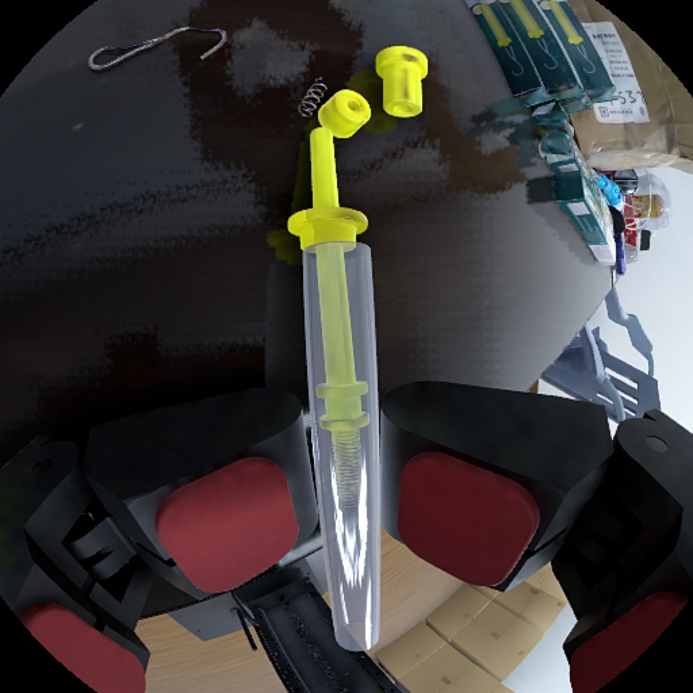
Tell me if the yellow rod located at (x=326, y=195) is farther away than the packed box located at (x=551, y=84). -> no
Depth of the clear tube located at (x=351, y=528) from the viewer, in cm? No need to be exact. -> Maybe 7 cm.
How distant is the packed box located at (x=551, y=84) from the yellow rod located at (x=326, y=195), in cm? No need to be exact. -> Approximately 24 cm.
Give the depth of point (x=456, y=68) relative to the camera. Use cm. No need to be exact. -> Estimated at 12 cm.
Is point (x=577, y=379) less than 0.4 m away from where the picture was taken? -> no
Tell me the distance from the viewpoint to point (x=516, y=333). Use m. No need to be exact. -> Approximately 0.17 m.
